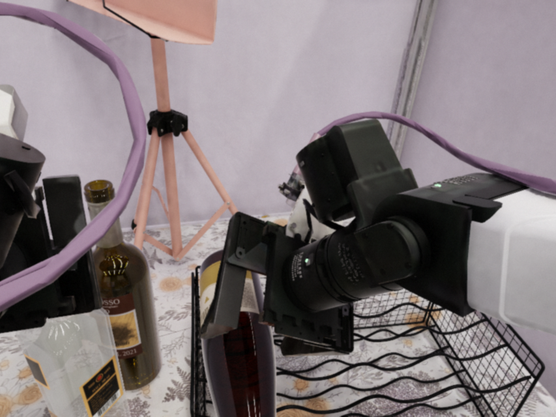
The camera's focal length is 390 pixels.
Input: What's the depth to the spot at (x=183, y=182) (cm)? Just the number.
Output: 84
Input: What's the depth to the black wire wine rack seen at (x=285, y=406) (cm)? Just the number.
Output: 39
Input: What's the depth to the spot at (x=173, y=413) (cm)? Just the number.
Output: 50
